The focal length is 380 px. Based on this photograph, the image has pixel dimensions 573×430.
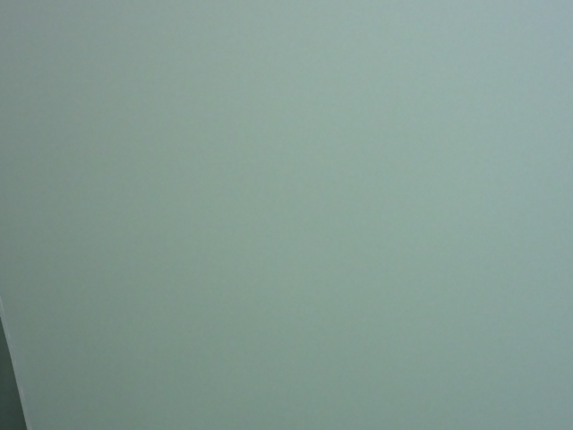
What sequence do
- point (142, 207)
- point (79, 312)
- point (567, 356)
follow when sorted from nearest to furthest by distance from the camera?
1. point (567, 356)
2. point (142, 207)
3. point (79, 312)

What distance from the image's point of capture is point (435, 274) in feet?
1.106

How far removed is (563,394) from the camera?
1.096 feet

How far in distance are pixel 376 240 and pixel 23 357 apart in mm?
603

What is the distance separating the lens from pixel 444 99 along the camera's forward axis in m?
0.289

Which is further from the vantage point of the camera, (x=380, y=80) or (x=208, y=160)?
(x=208, y=160)

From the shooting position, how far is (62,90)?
15.93 inches

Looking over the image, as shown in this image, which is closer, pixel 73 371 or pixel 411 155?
pixel 411 155

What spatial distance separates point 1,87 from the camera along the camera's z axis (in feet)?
1.414

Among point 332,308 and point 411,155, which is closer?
point 411,155

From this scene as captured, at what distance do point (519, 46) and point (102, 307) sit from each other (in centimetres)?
52.7

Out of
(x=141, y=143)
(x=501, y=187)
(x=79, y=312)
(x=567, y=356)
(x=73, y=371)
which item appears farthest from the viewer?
(x=73, y=371)

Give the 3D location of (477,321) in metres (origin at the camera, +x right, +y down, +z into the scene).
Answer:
(0.171, 0.095, 0.338)

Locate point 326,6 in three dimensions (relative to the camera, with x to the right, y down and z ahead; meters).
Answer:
(0.031, -0.162, 0.295)

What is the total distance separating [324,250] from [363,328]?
3.57 inches

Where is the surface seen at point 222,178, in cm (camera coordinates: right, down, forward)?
(-6.4, -3.6, 37.6)

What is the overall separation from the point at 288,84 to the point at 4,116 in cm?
35.3

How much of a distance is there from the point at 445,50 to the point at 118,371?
0.554 meters

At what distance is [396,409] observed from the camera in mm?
401

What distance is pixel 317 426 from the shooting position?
448mm

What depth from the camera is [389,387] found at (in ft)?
1.294

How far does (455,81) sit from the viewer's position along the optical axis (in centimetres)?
28.3

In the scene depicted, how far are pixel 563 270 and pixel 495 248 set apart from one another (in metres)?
0.052
